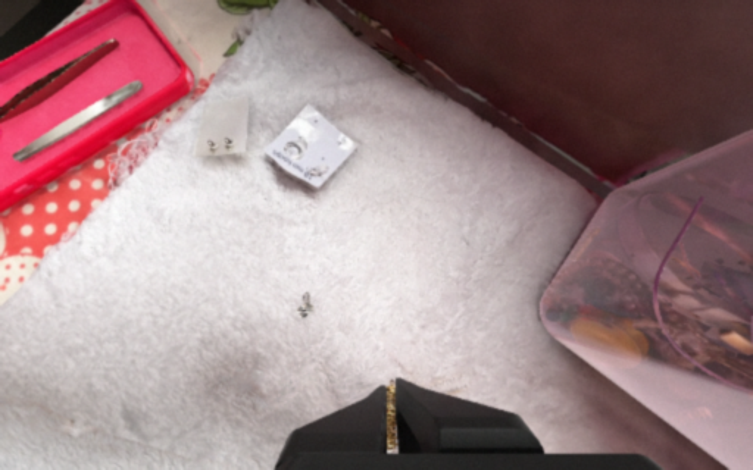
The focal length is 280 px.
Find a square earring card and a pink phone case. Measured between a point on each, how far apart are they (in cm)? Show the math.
Square earring card: pixel (318, 143), depth ≈ 16.8 cm
Pink phone case: pixel (128, 62), depth ≈ 18.0 cm
Gap in the image plane ≈ 13.8 cm
Depth gap = 18.0 − 16.8 = 1.2 cm
Total distance = √(gap in the image plane² + depth gap²) = √(13.8² + 1.2²) = 13.9 cm
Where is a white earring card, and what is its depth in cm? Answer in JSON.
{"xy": [224, 128], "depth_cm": 16.5}
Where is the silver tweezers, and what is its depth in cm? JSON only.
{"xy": [30, 152], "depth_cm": 16.5}
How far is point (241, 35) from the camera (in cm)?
18.8
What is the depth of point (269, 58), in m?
0.18
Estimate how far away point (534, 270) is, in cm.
16.8
